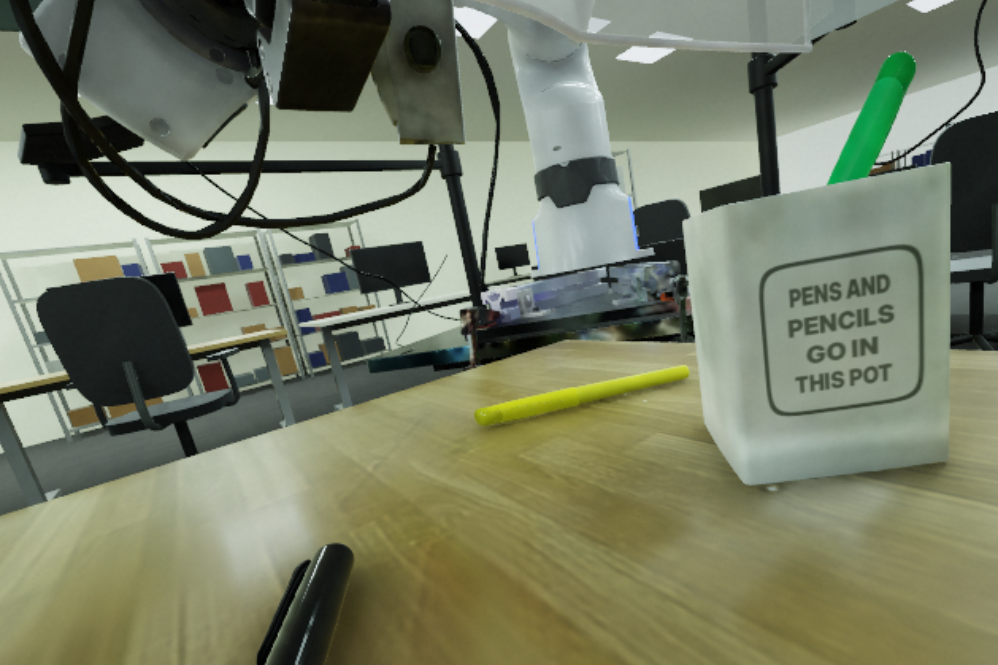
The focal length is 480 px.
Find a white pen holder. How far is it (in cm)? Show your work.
Position in the image: (789, 381)
Opposite edges: (815, 187), (847, 474)
Apparent size = √((847 - 815)² + (474 - 187)²) = 289 px
Actual size ≈ 9.4 cm
Distance from the camera = focal length · actual size / apparent size = 480 · 9.4 / 289 = 15.6 cm
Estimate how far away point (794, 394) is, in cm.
15.8
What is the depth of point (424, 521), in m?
0.187
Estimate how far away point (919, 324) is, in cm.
15.0
